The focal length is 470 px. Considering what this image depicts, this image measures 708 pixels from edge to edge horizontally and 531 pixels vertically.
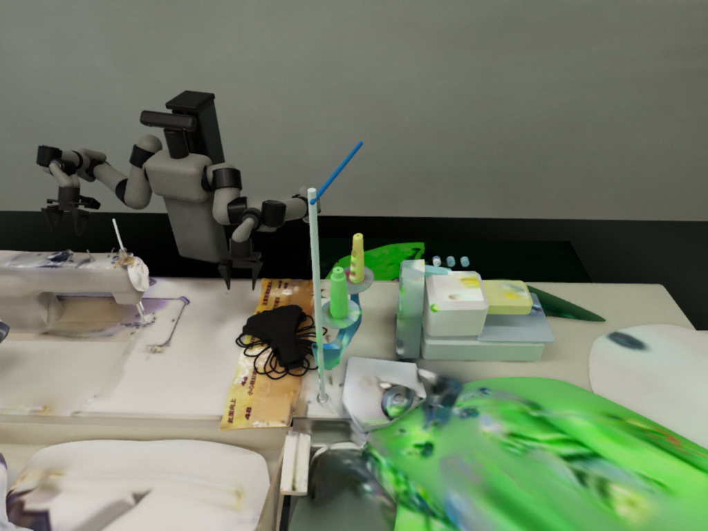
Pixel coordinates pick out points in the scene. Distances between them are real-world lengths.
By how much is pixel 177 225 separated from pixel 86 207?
11.72 inches

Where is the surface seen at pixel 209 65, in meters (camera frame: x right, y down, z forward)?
(-0.796, -1.100, 2.596)

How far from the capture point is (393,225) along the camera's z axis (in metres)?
3.131

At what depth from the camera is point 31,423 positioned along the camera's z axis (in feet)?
3.992

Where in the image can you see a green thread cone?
[339,303]

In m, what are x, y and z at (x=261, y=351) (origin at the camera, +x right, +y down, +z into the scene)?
(-0.264, 0.244, 1.341)

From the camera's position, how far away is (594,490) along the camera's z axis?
1.000m

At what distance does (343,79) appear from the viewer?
2.634 metres

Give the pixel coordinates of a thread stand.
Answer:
(348, 330)

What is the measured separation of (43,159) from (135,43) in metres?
1.426

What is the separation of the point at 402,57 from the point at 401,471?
7.161 ft

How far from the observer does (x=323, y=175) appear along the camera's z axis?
301.9cm

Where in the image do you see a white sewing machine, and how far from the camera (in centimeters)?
[135, 315], 145.2 centimeters

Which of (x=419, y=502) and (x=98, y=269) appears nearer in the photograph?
(x=419, y=502)

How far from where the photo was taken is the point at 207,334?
54.92 inches

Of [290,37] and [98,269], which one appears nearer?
[98,269]

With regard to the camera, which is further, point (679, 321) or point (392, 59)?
point (392, 59)

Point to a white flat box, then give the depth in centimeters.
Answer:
[364,398], 120.4 centimeters

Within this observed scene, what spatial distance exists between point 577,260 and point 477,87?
1146 mm

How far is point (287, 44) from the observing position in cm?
252.2

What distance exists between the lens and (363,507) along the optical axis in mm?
1028

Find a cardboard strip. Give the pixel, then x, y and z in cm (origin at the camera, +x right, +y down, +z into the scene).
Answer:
(260, 391), at (-24.5, 33.0, 123.7)
